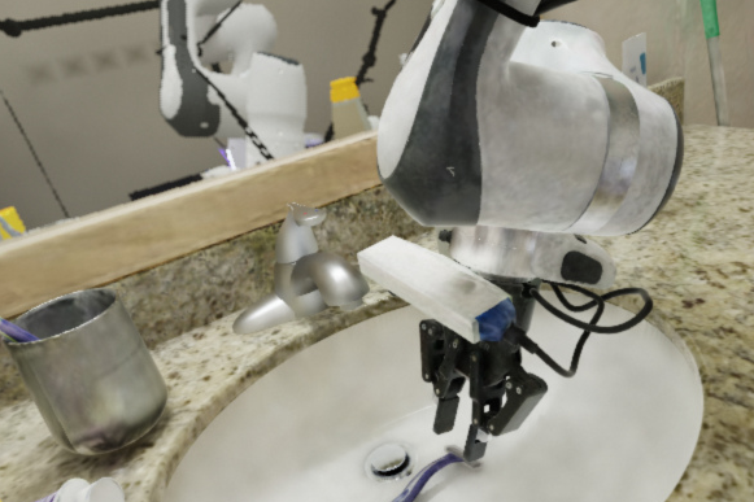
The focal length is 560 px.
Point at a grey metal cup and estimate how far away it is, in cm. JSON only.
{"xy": [88, 394], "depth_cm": 40.1}
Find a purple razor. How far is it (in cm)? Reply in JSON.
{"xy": [405, 498], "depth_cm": 52.7}
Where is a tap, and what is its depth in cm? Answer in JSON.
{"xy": [306, 279], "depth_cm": 53.1}
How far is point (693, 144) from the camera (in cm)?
85.4
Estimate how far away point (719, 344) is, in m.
0.424
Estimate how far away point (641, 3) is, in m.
0.850
